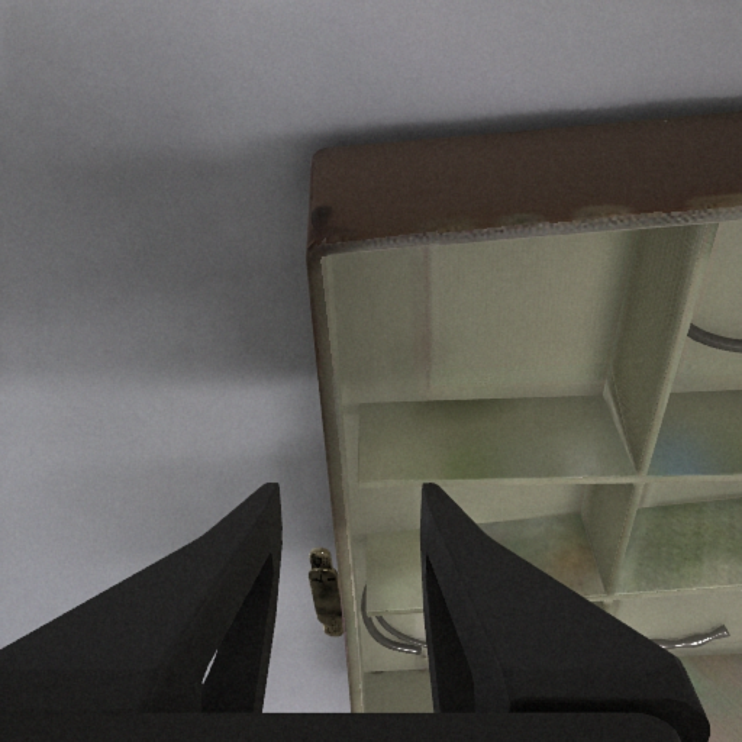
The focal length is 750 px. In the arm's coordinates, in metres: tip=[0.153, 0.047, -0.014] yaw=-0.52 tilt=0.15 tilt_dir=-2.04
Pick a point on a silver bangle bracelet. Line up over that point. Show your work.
Silver bangle bracelet: pixel (709, 636)
Going straight down, the gripper lands at: (354, 307)
Gap right in the image ≈ 0.141 m
Gap up in the image ≈ -0.154 m
Image right, in the arm's axes = (cos(yaw), sin(yaw)) = (cos(-0.52), sin(-0.52)) = (0.868, -0.497)
Image up, in the arm's axes = (-sin(yaw), cos(yaw)) = (0.497, 0.868)
Move = gap right × image right + gap up × image up = 0.141 × (0.868, -0.497) + (-0.154) × (0.497, 0.868) = (0.046, -0.204) m
Goal = tip + move = (0.153, 0.047) + (0.046, -0.204) = (0.199, -0.157) m
Length of the move = √(0.046² + (-0.204)²) = 0.209 m
Lined up before moving (within 0.02 m)? 0.209 ≥ 0.02, so no
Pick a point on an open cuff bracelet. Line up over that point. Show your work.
Open cuff bracelet: pixel (729, 344)
Going straight down, the gripper lands at: (354, 307)
Gap right in the image ≈ 0.109 m
Gap up in the image ≈ -0.010 m
Image right, in the arm's axes = (cos(yaw), sin(yaw)) = (cos(-0.52), sin(-0.52)) = (0.868, -0.497)
Image up, in the arm's axes = (-sin(yaw), cos(yaw)) = (0.497, 0.868)
Move = gap right × image right + gap up × image up = 0.109 × (0.868, -0.497) + (-0.010) × (0.497, 0.868) = (0.090, -0.063) m
Goal = tip + move = (0.153, 0.047) + (0.090, -0.063) = (0.243, -0.016) m
Length of the move = √(0.090² + (-0.063)²) = 0.110 m
Lined up before moving (within 0.02 m)? 0.110 ≥ 0.02, so no
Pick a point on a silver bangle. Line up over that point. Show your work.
Silver bangle: pixel (373, 632)
Going straight down, the gripper lands at: (354, 307)
Gap right in the image ≈ 0.006 m
Gap up in the image ≈ -0.149 m
Image right, in the arm's axes = (cos(yaw), sin(yaw)) = (cos(-0.52), sin(-0.52)) = (0.868, -0.497)
Image up, in the arm's axes = (-sin(yaw), cos(yaw)) = (0.497, 0.868)
Move = gap right × image right + gap up × image up = 0.006 × (0.868, -0.497) + (-0.149) × (0.497, 0.868) = (-0.069, -0.132) m
Goal = tip + move = (0.153, 0.047) + (-0.069, -0.132) = (0.084, -0.085) m
Length of the move = √((-0.069)² + (-0.132)²) = 0.149 m
Lined up before moving (within 0.02 m)? 0.149 ≥ 0.02, so no
